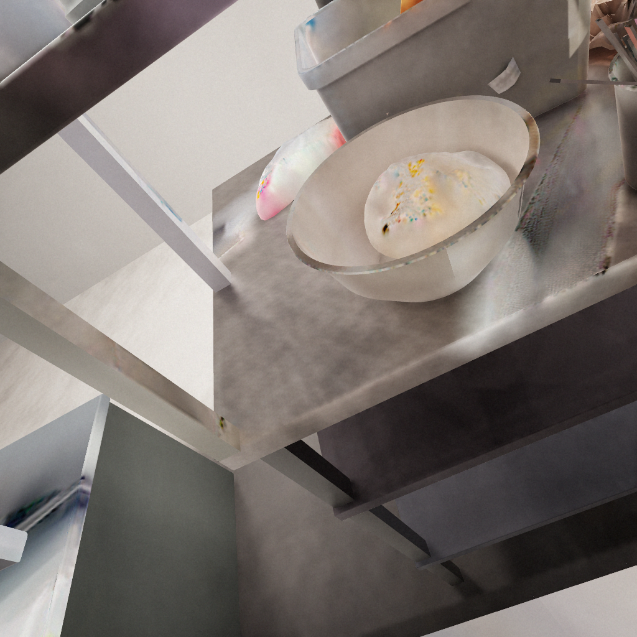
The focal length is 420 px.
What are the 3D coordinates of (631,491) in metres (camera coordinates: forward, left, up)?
(0.771, -0.569, -0.315)

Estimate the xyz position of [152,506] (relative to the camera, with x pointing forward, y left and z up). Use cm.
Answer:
(113.3, 44.3, -50.2)

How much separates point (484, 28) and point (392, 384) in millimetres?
364

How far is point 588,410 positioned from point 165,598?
103.9 cm

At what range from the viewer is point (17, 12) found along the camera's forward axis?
10.58 inches

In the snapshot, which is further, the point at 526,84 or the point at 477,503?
the point at 477,503

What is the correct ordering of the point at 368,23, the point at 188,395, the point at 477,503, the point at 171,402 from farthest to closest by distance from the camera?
the point at 477,503 → the point at 368,23 → the point at 188,395 → the point at 171,402

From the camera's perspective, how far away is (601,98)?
467mm

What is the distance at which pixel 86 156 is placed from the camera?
0.453 metres

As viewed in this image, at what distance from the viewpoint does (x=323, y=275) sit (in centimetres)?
51.2

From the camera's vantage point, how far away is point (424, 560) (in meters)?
0.847

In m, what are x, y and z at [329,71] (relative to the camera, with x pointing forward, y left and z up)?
(0.433, -0.011, 0.252)

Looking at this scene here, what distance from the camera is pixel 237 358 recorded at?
1.624 feet

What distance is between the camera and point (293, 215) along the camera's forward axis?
0.415m

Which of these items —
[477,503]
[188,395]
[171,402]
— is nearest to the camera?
[171,402]

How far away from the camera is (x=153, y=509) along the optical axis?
3.712ft

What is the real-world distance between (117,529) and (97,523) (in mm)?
58

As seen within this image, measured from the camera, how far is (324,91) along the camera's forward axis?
18.04 inches

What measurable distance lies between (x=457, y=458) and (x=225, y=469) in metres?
1.142

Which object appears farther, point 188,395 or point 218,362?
point 218,362

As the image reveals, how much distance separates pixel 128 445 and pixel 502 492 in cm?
94.1

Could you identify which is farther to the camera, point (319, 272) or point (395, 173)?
point (319, 272)

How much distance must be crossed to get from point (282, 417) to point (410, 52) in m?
0.390
